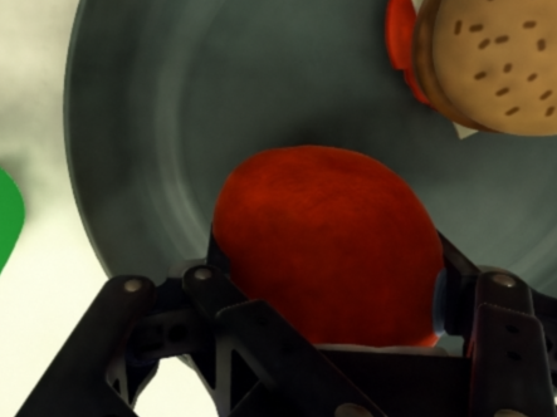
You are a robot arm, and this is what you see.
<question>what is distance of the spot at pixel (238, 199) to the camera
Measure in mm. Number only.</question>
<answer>134</answer>
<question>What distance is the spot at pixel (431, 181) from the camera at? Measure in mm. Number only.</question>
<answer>199</answer>
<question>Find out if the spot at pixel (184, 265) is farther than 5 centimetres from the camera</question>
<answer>Yes</answer>
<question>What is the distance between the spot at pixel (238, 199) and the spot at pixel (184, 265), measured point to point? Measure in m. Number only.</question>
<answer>0.026</answer>
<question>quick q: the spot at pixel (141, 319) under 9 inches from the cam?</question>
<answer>Yes</answer>
